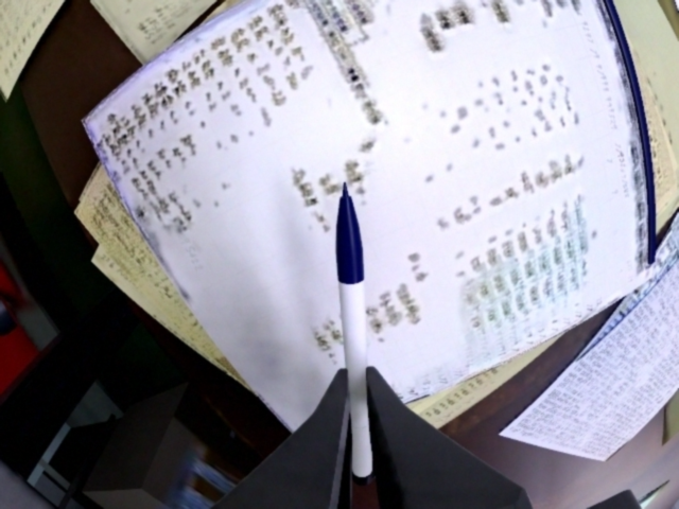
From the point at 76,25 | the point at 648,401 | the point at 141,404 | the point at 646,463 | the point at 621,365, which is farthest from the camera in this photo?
the point at 141,404

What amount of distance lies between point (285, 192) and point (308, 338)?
0.070 metres

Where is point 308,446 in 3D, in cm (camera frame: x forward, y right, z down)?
(6.1, -0.6, 3.9)

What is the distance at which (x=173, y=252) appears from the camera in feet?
0.462

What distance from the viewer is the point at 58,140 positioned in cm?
12.6

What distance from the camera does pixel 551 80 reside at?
111 mm

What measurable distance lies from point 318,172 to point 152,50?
93mm

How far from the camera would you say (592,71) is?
108mm

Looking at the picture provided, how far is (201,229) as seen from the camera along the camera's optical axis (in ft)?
0.449

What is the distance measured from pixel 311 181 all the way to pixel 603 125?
0.138 metres

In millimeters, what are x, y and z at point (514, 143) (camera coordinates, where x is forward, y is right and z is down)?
(123, 72, -46)

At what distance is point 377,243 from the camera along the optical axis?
0.457 feet

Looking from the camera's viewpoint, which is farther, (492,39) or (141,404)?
(141,404)

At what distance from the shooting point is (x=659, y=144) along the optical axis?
12.0 centimetres

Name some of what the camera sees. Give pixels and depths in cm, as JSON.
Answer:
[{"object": "white pen", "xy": [355, 339], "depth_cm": 10.2}, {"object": "cream form sheet", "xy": [126, 285], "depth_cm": 15.2}]

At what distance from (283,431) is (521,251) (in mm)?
175

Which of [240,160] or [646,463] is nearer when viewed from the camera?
[240,160]

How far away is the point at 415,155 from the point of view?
0.126 m
